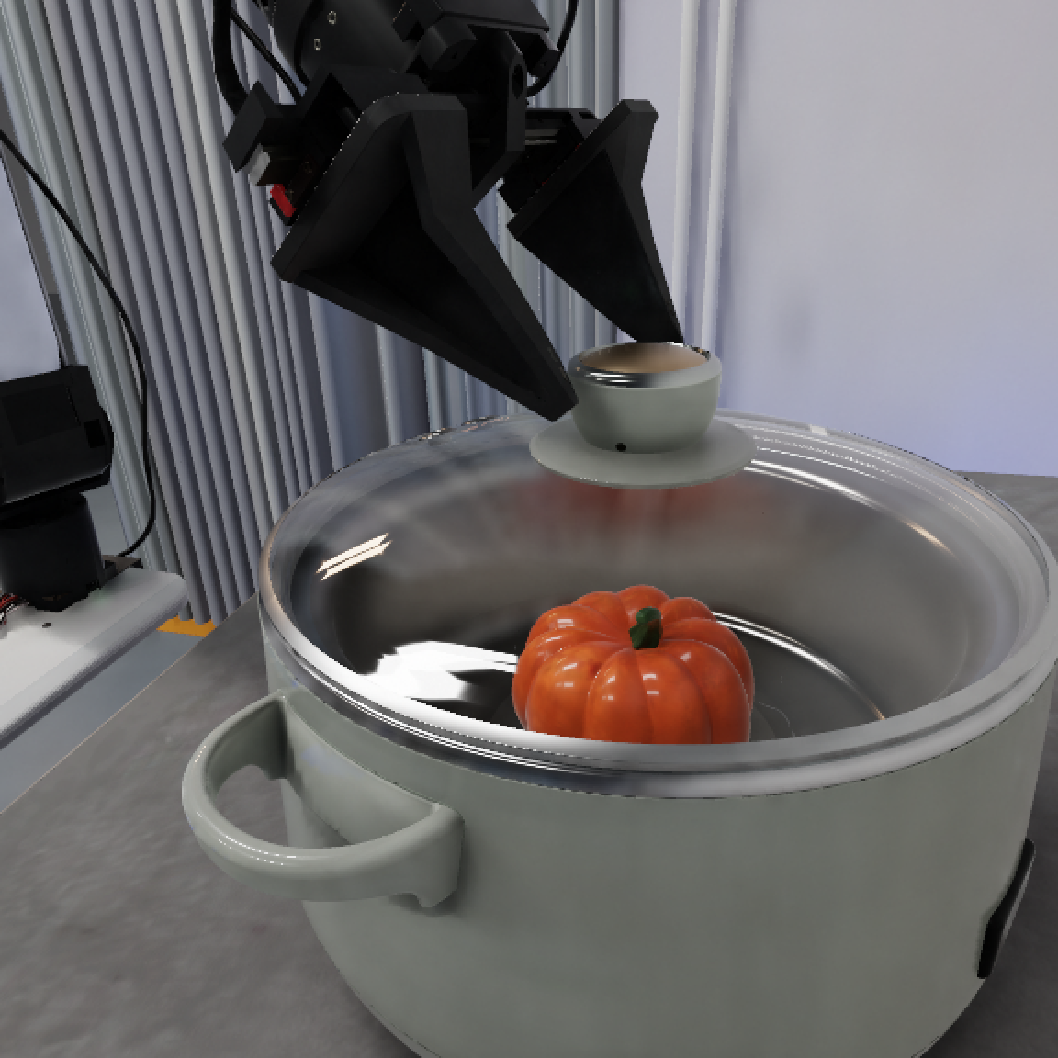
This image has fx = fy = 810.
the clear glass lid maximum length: 22 centimetres.
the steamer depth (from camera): 17 centimetres.
